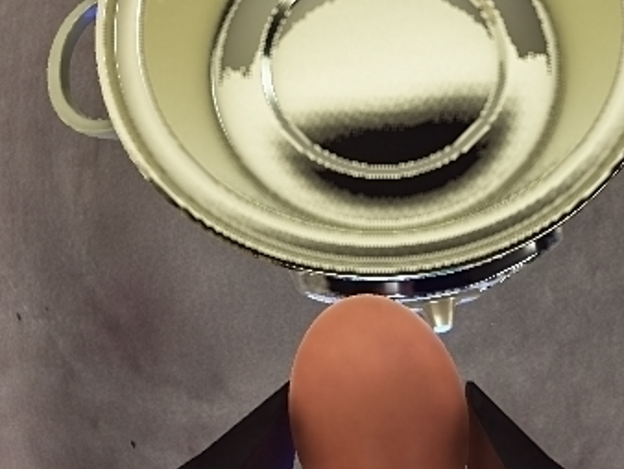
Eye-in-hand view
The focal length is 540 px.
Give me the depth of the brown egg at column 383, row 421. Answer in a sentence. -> The distance between the lens and the brown egg at column 383, row 421 is 10.4 centimeters.
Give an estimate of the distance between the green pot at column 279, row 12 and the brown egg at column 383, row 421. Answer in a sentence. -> Between the green pot at column 279, row 12 and the brown egg at column 383, row 421, the distance is 25.4 centimeters.
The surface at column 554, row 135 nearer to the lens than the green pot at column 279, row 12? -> Yes.
